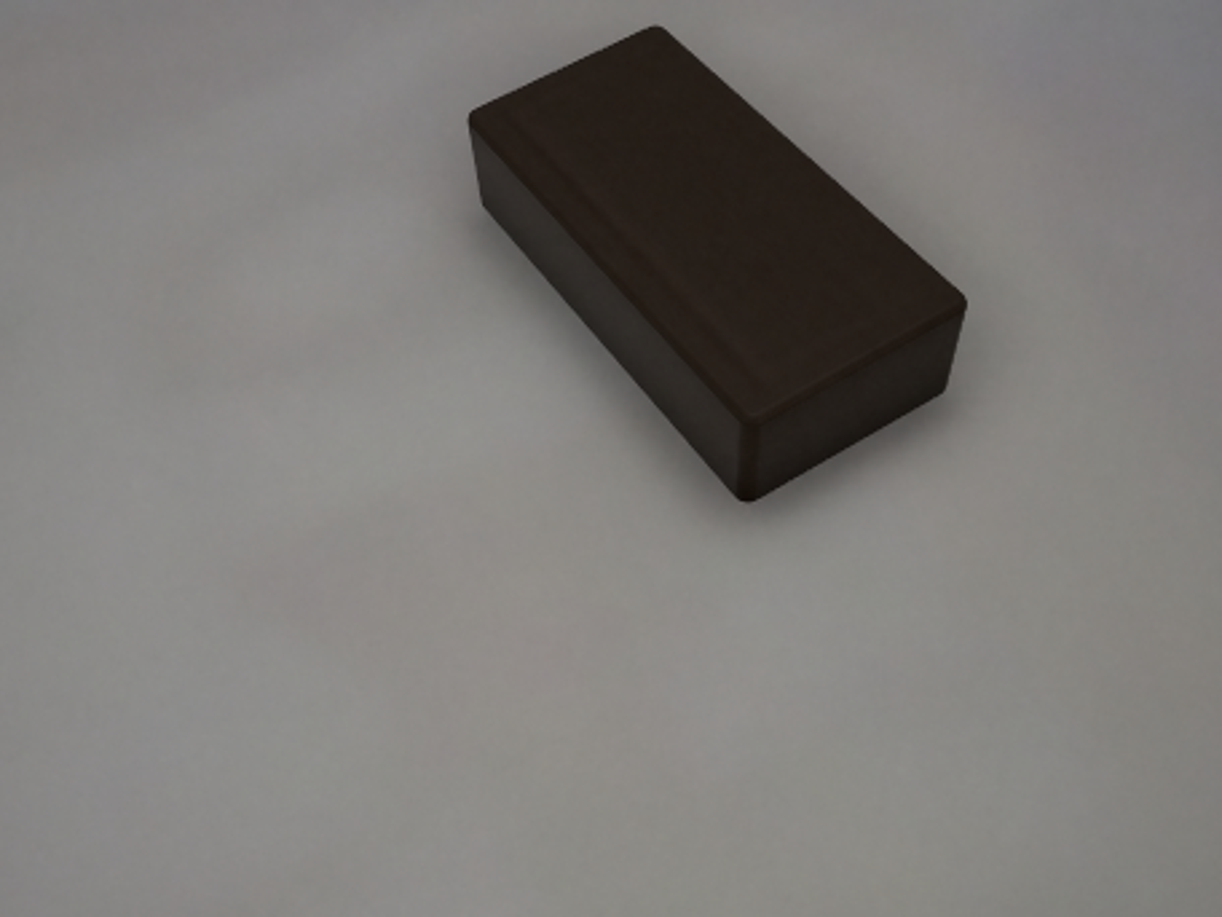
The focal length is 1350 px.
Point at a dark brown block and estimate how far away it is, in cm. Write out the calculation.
Pixel: (663, 207)
Edge pixels: (602, 342), (812, 161)
Size in the image = √((812 − 602)² + (342 − 161)²) = 277 px
Actual size ≈ 3.0 cm
Depth = focal length × actual size / size in the image = 1350 × 3.0 / 277 = 14.6 cm
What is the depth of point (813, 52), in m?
0.183
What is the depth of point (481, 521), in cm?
14.5
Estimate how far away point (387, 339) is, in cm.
16.1
